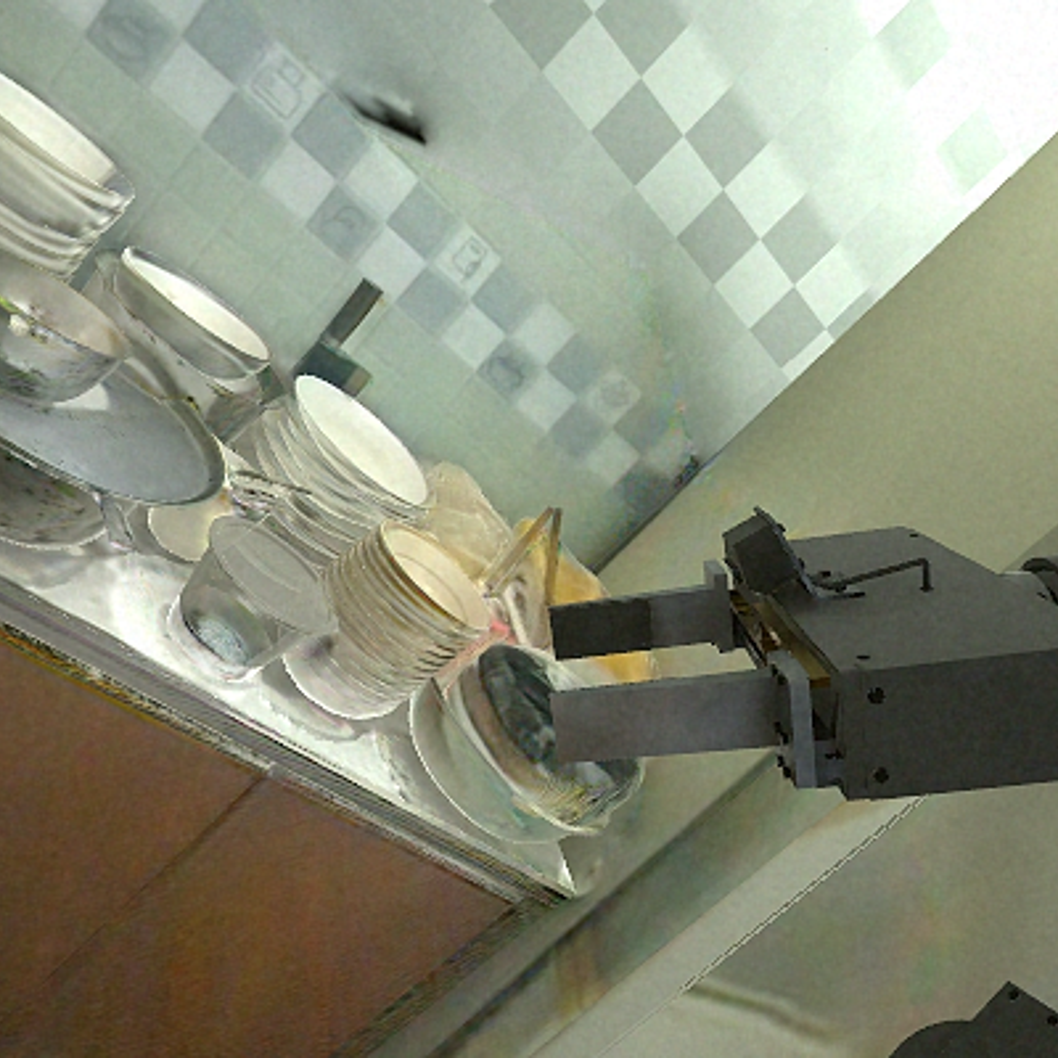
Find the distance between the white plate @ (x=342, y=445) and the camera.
That's 115.7cm.
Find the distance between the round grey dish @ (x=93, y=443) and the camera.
That's 77.7cm.
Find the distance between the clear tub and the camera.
That's 82.8cm.
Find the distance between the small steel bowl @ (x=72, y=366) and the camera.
That's 71.1cm.
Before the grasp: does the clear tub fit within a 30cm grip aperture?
yes
